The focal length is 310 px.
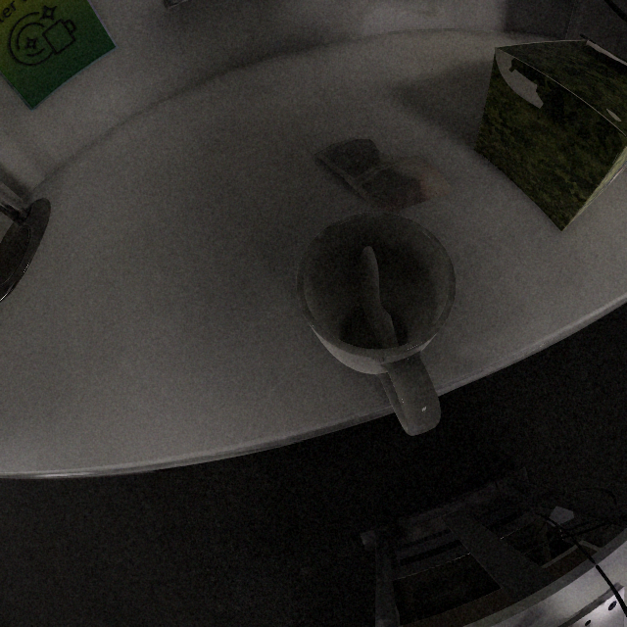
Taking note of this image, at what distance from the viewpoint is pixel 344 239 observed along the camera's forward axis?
0.156 meters

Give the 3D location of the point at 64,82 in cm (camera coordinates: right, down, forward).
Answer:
(-42.8, -39.6, 31.1)

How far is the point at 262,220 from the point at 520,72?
0.269 m

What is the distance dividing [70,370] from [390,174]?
387 millimetres

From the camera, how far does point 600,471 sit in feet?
2.524

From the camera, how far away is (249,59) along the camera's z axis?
41.8 cm

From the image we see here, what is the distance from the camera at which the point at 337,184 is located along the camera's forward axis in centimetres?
28.4

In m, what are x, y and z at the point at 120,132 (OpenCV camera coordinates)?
(-0.348, -0.327, 0.427)

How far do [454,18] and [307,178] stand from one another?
537mm

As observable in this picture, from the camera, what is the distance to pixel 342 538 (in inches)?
35.53

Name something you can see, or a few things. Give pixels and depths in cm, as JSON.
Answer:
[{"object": "long slender strip", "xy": [370, 278], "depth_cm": 15.9}, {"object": "mug", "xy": [324, 290], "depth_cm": 17.8}]

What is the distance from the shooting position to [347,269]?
0.601 ft

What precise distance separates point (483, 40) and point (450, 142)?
15.79 inches

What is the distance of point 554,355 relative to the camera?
0.982 meters

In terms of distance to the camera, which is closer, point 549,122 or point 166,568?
point 549,122

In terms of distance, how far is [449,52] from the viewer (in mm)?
366

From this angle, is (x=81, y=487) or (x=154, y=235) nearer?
(x=154, y=235)

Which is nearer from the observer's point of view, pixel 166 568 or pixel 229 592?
pixel 229 592
